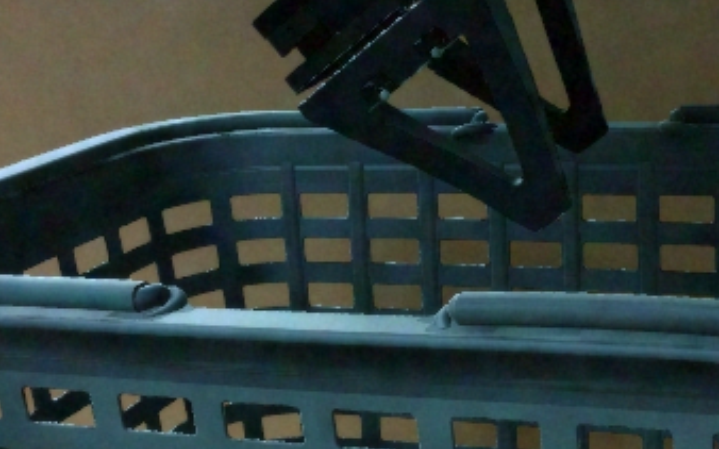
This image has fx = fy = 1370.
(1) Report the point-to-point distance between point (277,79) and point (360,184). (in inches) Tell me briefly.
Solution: Straight line: 6.0 inches.
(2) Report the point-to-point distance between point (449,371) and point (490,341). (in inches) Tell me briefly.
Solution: Straight line: 1.1 inches.
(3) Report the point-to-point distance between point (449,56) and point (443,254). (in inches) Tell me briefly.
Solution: Straight line: 13.0 inches.
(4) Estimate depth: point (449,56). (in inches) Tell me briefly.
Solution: I'd say 19.1 inches.
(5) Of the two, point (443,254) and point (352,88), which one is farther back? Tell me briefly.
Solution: Point (443,254), by depth.
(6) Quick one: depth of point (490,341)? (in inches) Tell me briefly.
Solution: It's 13.5 inches away.
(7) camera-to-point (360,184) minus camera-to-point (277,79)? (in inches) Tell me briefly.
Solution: -5.1 inches, approximately.
